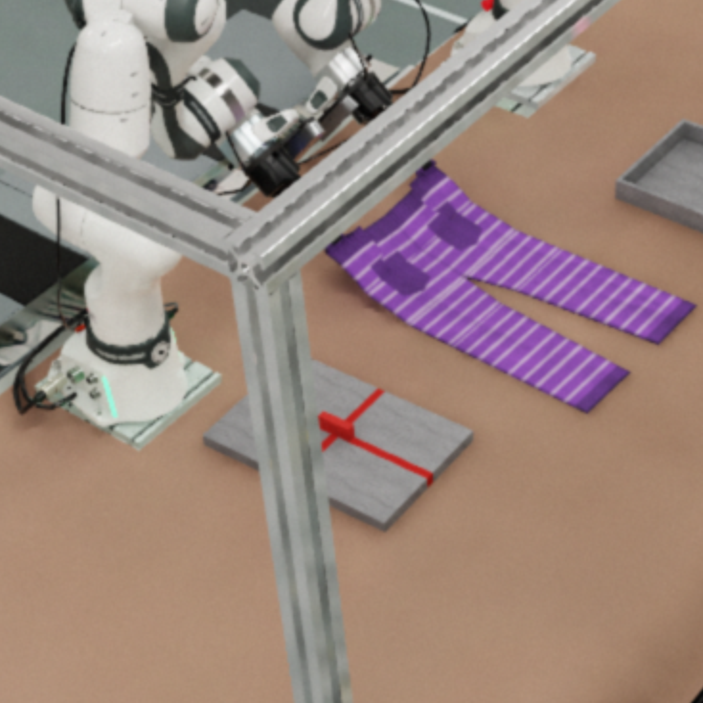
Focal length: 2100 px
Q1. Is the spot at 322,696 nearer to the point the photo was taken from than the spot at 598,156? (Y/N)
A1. Y.

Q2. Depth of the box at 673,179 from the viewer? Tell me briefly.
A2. Maybe 3.55 meters.

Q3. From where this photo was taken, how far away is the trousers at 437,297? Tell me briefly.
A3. Roughly 3.36 meters.

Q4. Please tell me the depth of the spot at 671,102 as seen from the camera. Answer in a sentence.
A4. The camera is 3.72 meters from the spot at 671,102.

